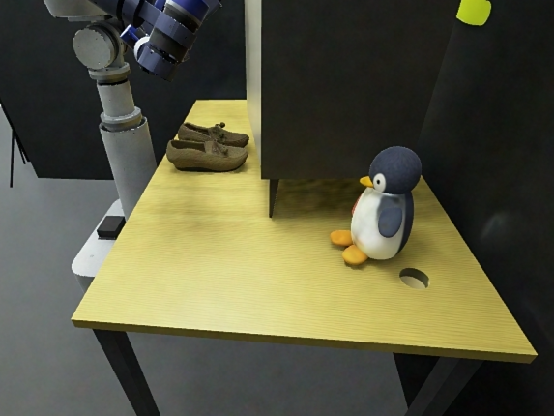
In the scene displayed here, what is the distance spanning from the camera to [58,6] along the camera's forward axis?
79.3 centimetres

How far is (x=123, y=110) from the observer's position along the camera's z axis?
104.5 centimetres

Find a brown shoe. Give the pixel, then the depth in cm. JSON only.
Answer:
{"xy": [230, 161], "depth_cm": 98.4}

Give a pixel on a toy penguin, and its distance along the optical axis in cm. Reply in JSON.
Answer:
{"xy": [378, 222], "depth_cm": 64.7}

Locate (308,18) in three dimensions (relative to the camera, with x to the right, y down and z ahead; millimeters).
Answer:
(50, -318, 574)

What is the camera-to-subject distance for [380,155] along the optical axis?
0.66m

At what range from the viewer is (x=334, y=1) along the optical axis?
563mm

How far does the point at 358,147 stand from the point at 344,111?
3.39 inches

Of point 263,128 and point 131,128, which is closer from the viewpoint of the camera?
point 263,128

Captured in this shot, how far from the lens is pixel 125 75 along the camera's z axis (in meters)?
1.00

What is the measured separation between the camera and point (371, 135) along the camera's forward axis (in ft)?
2.33

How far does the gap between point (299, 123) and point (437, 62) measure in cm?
25.6

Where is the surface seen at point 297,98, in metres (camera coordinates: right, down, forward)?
(0.036, -0.213, 0.652)

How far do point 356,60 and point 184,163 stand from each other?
57.0 cm

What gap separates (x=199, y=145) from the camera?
3.339 feet

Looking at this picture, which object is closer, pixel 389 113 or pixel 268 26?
pixel 268 26

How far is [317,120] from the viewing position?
68.2 cm

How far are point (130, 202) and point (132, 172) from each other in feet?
0.44

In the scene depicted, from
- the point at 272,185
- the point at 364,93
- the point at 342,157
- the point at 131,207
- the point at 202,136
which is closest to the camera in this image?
the point at 364,93
